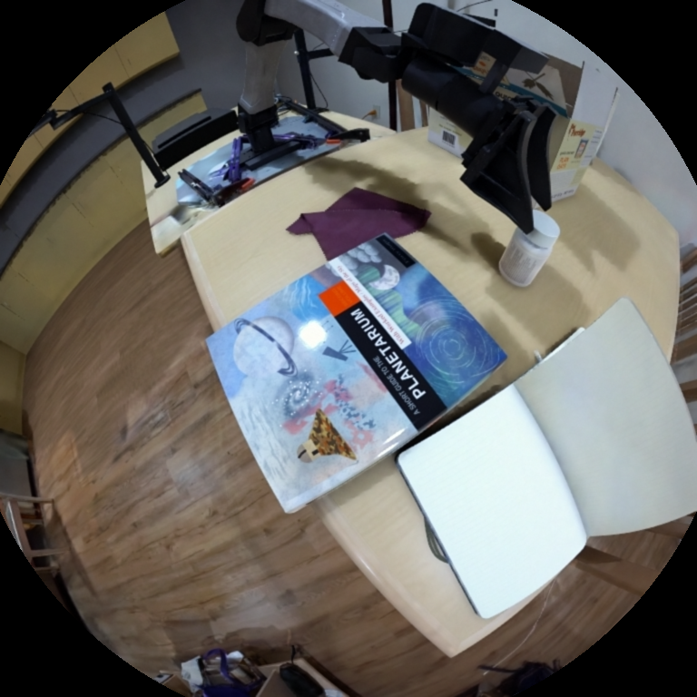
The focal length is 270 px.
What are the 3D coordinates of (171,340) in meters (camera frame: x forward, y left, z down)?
(1.234, 0.977, -0.042)

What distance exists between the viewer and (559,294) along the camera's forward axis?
272mm

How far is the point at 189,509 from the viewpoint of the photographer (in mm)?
879

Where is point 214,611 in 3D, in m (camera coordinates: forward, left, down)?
(0.663, 0.610, 1.198)

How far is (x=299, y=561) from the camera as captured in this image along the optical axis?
779 millimetres

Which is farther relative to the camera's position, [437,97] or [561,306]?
[561,306]

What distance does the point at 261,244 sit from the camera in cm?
35.0

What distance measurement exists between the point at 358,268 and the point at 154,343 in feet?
4.875

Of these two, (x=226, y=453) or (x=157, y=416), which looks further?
(x=157, y=416)

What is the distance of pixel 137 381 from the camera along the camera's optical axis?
115.9 cm

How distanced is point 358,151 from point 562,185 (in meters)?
0.413

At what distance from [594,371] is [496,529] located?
0.157m

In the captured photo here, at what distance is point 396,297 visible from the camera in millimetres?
256

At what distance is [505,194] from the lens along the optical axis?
0.191 meters

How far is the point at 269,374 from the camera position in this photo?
23.8 centimetres

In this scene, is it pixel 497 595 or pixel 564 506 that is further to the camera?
pixel 564 506

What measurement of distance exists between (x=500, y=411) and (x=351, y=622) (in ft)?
3.663
